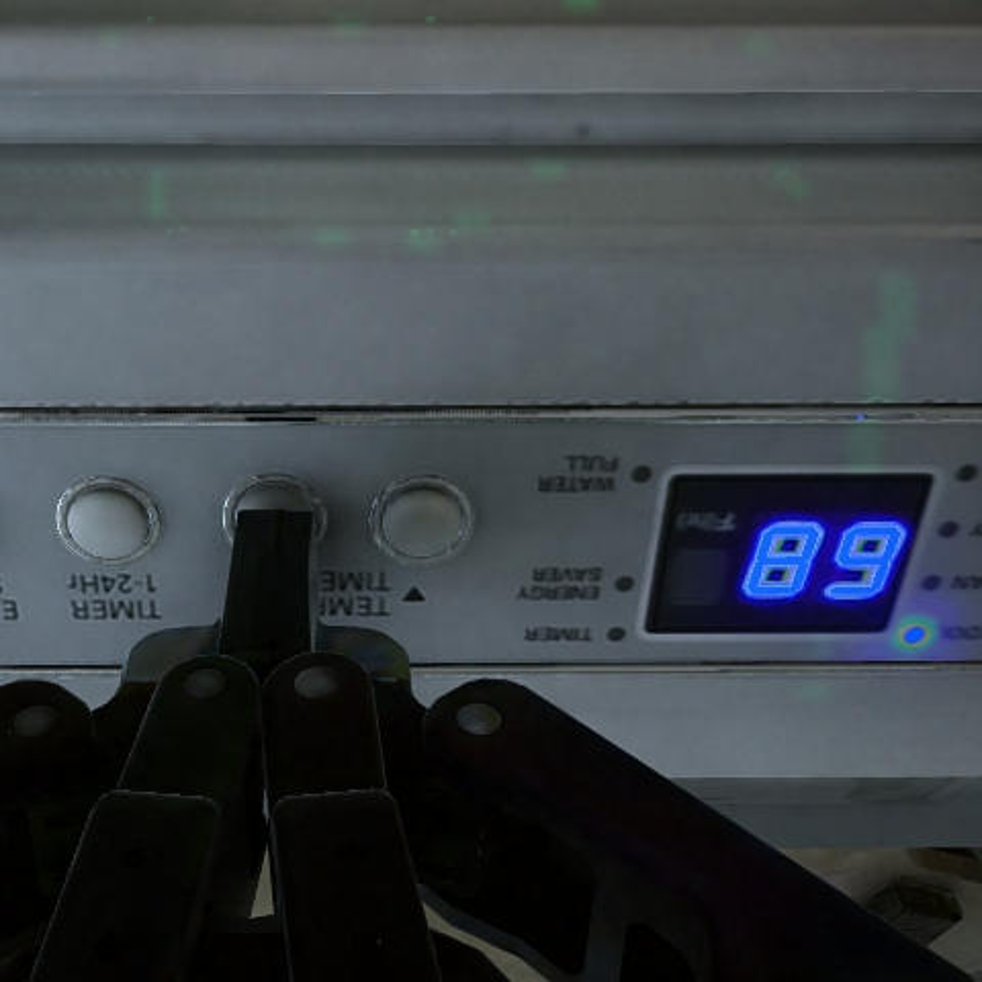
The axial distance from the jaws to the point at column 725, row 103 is 2 centimetres.
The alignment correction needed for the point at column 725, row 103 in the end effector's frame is 6 centimetres to the right and 6 centimetres up.
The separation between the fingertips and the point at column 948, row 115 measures 12 centimetres.
